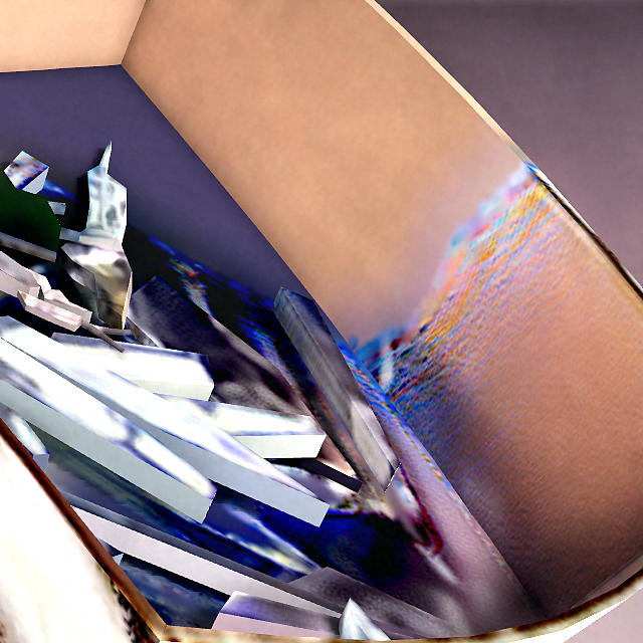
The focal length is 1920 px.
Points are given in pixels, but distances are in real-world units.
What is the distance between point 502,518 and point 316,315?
12.0 centimetres

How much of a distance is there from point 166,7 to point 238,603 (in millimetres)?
367

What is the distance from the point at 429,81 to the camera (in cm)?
82.8

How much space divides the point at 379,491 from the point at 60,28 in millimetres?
297

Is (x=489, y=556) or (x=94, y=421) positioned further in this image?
(x=489, y=556)

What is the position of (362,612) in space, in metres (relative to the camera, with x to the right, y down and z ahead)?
(0.015, 0.104, 0.685)

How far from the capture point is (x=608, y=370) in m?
0.748

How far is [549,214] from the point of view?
776 millimetres

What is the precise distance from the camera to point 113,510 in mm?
738

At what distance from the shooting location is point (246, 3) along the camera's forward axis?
0.906m

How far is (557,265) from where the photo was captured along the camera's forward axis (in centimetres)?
77.2

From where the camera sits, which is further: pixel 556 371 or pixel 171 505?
pixel 556 371

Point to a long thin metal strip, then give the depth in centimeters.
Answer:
[74, 317], 76.9 centimeters

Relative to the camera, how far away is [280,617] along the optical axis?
691mm

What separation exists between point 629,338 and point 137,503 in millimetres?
201

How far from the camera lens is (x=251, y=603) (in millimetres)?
691

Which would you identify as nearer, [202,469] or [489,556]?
[202,469]

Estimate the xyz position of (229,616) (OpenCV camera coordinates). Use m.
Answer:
(-0.033, 0.105, 0.684)
